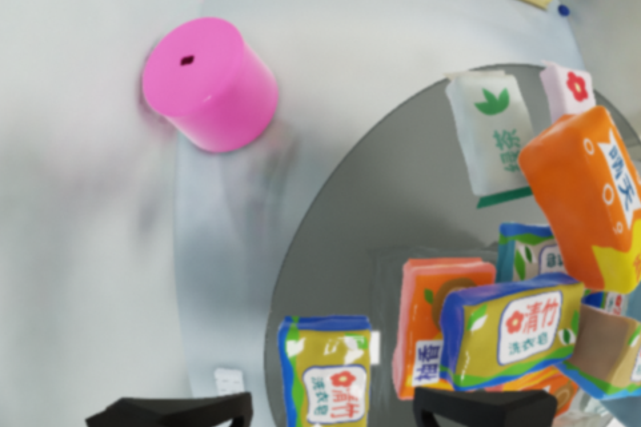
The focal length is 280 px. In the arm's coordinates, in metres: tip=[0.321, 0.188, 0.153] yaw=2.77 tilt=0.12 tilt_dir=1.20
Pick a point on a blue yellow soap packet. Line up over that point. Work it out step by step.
Blue yellow soap packet: at (312, 352)
Going straight down, the gripper lands at: (333, 350)
Offset right in the image ≈ -0.014 m
Offset up in the image ≈ -0.002 m
Image right, in the arm's axes = (cos(yaw), sin(yaw)) = (cos(2.77), sin(2.77)) = (-0.932, 0.363)
Image up, in the arm's axes = (-sin(yaw), cos(yaw)) = (-0.363, -0.932)
Move = offset right × image right + offset up × image up = -0.014 × (-0.932, 0.363) + (-0.002) × (-0.363, -0.932) = (0.014, -0.003) m
Goal = tip + move = (0.321, 0.188) + (0.014, -0.003) = (0.335, 0.185) m
Length of the move = √(0.014² + (-0.003)²) = 0.014 m
Lined up before the move (within 0.02 m)? 0.014 < 0.02, so yes
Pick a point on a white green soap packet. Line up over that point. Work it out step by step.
White green soap packet: at (500, 120)
Going straight down, the gripper lands at: (333, 350)
Offset right in the image ≈ 0.129 m
Offset up in the image ≈ 0.165 m
Image right, in the arm's axes = (cos(yaw), sin(yaw)) = (cos(2.77), sin(2.77)) = (-0.932, 0.363)
Image up, in the arm's axes = (-sin(yaw), cos(yaw)) = (-0.363, -0.932)
Move = offset right × image right + offset up × image up = 0.129 × (-0.932, 0.363) + 0.165 × (-0.363, -0.932) = (-0.180, -0.107) m
Goal = tip + move = (0.321, 0.188) + (-0.180, -0.107) = (0.141, 0.081) m
Length of the move = √((-0.180)² + (-0.107)²) = 0.209 m
Lined up before the move (within 0.02 m)? 0.209 ≥ 0.02, so no
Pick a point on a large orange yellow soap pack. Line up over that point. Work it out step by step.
Large orange yellow soap pack: at (579, 210)
Going straight down, the gripper lands at: (333, 350)
Offset right in the image ≈ 0.158 m
Offset up in the image ≈ 0.095 m
Image right, in the arm's axes = (cos(yaw), sin(yaw)) = (cos(2.77), sin(2.77)) = (-0.932, 0.363)
Image up, in the arm's axes = (-sin(yaw), cos(yaw)) = (-0.363, -0.932)
Move = offset right × image right + offset up × image up = 0.158 × (-0.932, 0.363) + 0.095 × (-0.363, -0.932) = (-0.182, -0.031) m
Goal = tip + move = (0.321, 0.188) + (-0.182, -0.031) = (0.139, 0.157) m
Length of the move = √((-0.182)² + (-0.031)²) = 0.185 m
Lined up before the move (within 0.02 m)? 0.185 ≥ 0.02, so no
